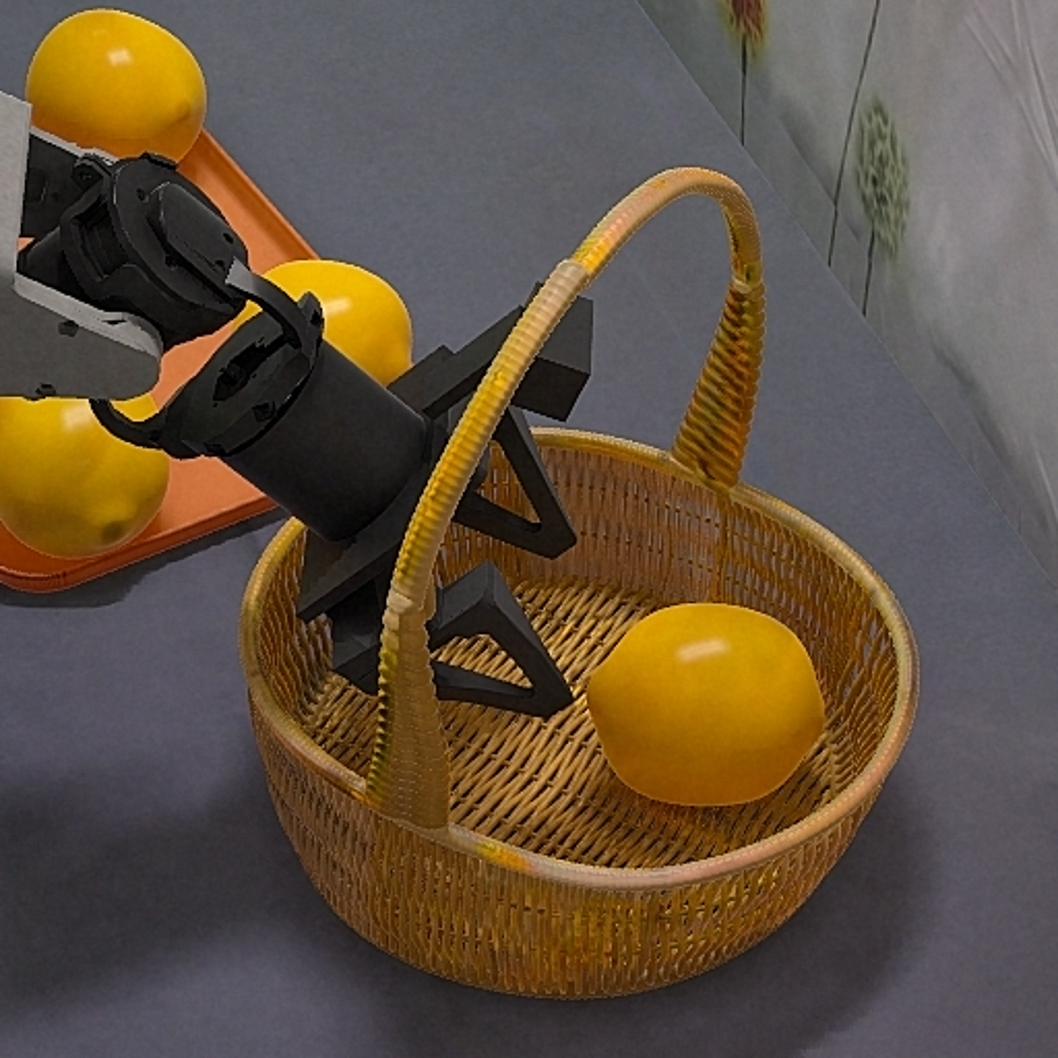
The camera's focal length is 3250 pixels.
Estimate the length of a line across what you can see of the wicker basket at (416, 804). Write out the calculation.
Physical size ≈ 23.8 cm
Opposite edges: (254, 733), (814, 522)
Size in the image = sqrt((814 - 254)^2 + (733 - 522)^2) = 598 px
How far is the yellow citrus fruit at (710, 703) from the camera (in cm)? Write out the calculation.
Physical size ≈ 8.6 cm
Opposite edges: (599, 740), (813, 669)
Size in the image = sqrt((813 - 599)^2 + (740 - 669)^2) = 225 px
Distance = focal length * physical size / size in the image = 3250 * 8.6 / 225 = 124.2 cm
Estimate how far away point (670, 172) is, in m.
1.133
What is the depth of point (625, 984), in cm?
120.3
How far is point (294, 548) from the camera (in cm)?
127.0
